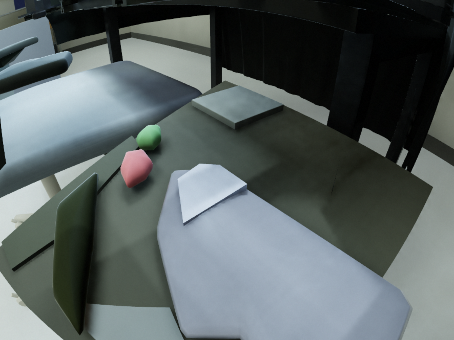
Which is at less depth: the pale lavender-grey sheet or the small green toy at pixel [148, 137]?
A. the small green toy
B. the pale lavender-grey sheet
B
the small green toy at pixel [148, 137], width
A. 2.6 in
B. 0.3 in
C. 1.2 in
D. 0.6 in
C
